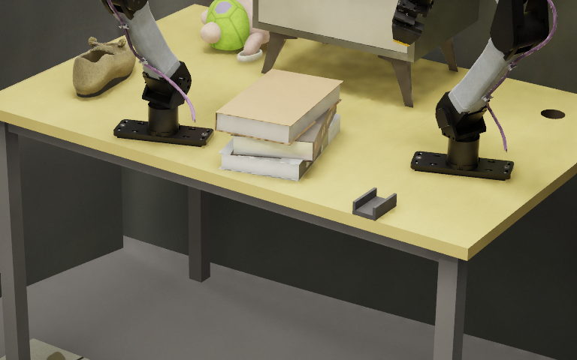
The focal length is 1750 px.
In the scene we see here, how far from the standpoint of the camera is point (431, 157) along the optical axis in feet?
11.481

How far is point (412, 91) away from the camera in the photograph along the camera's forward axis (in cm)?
376.4

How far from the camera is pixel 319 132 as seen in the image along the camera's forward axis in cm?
345.9

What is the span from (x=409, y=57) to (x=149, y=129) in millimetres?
571

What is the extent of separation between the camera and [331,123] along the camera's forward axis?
11.782 ft

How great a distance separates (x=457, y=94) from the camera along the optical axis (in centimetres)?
338.9

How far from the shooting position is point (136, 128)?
3.612 metres

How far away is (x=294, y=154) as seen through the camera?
342.3 centimetres

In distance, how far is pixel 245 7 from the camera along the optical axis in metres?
4.065

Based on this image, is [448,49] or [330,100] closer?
[330,100]

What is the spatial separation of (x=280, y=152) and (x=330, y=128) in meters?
0.192

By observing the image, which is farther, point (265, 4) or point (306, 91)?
point (265, 4)

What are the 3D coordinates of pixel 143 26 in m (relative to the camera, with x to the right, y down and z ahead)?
(-0.285, -0.301, 3.432)

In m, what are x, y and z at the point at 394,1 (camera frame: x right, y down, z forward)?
(0.221, -0.373, 3.665)

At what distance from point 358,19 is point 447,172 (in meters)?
0.455

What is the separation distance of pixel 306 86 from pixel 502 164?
0.428 m

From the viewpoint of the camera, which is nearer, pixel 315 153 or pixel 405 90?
pixel 315 153
